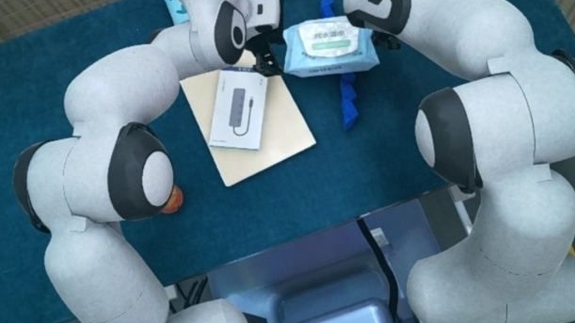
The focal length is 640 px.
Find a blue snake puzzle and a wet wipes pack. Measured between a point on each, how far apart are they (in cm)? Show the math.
Blue snake puzzle: at (345, 88), depth ≈ 139.1 cm
Wet wipes pack: at (318, 56), depth ≈ 133.0 cm
Gap in the image plane ≈ 9.0 cm
Depth gap = 139.1 − 133.0 = 6.1 cm
Straight-line distance = √(gap in the image plane² + depth gap²) = √(9.0² + 6.1²) = 10.9 cm
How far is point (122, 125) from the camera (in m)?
0.809
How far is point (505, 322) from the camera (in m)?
0.902
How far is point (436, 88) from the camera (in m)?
1.403
